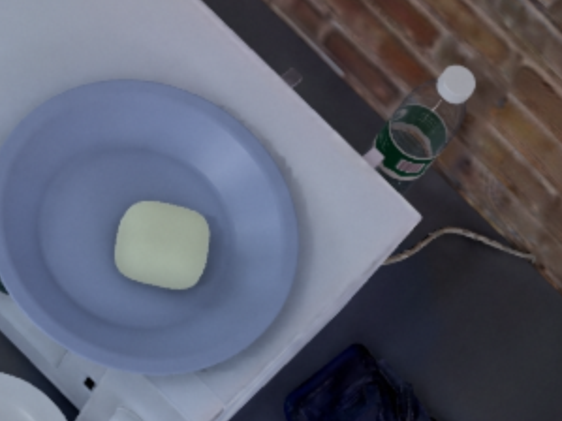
(1) Now determine: the surface at (297, 378) or the pale blue plate at (85, 183), which is farther from the camera?
Solution: The surface at (297, 378)
(2) Now determine: the surface at (403, 292) or the surface at (294, 194), which is farther from the camera?
Solution: The surface at (403, 292)
(3) Now determine: the surface at (262, 412) or the surface at (93, 200), which is farther from the camera?
Solution: The surface at (262, 412)
(4) What is the distance between the camera and the pale yellow block at (155, 249)?
Solution: 1.52 m
(5) I'd like the distance from the camera to the surface at (320, 258).
Solution: 1.61 m
(6) Please report the distance between the lens and the surface at (282, 104).
Solution: 1.66 m
